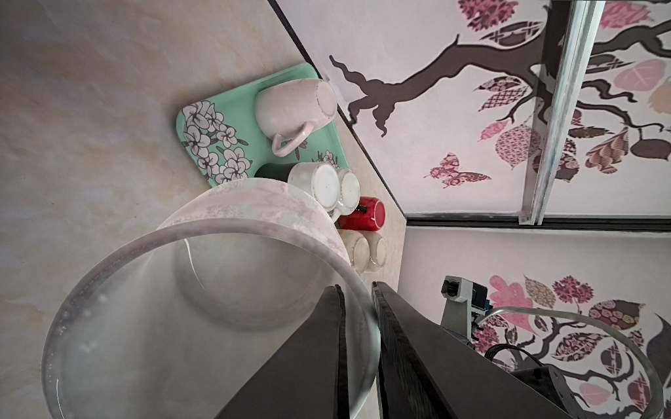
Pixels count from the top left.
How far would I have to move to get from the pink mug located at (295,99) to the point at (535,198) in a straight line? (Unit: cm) 73.2 cm
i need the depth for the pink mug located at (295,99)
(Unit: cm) 33.0 cm
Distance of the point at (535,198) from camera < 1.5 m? yes
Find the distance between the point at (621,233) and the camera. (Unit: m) 0.736 m
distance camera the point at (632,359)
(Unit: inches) 24.2 in
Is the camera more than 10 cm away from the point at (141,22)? yes
